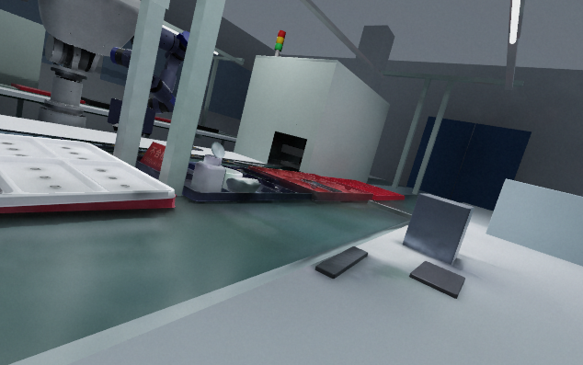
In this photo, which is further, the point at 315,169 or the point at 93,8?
the point at 315,169

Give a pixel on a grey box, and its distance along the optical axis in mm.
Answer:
[444, 233], 645 mm

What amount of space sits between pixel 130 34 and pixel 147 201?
1.044 metres

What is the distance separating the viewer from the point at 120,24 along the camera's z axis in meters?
1.161

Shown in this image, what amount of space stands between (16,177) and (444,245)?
786 mm

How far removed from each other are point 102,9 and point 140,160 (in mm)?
665

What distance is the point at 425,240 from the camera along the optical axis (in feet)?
2.193

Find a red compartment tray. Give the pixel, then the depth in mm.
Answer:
[352, 193], 1224 mm

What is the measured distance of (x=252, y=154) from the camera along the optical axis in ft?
6.125

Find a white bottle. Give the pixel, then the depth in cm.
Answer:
[203, 177], 66.9 cm

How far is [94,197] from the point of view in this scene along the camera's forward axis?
1.353ft

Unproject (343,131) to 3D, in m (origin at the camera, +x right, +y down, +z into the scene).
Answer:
(0.329, -0.318, 1.811)

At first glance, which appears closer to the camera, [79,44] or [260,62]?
[79,44]

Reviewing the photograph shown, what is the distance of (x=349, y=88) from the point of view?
67.70 inches

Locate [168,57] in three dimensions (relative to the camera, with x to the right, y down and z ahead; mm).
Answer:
(-607, -623, 1451)

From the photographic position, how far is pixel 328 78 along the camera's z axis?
1.559 metres

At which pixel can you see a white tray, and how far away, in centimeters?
[38, 161], 51.1 centimeters

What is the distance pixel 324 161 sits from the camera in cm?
173.0

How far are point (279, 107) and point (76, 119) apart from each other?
3.274 feet

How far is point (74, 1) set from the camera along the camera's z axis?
1031mm

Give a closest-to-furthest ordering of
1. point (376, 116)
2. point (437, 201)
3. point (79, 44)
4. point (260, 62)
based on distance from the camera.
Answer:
point (437, 201) < point (79, 44) < point (260, 62) < point (376, 116)
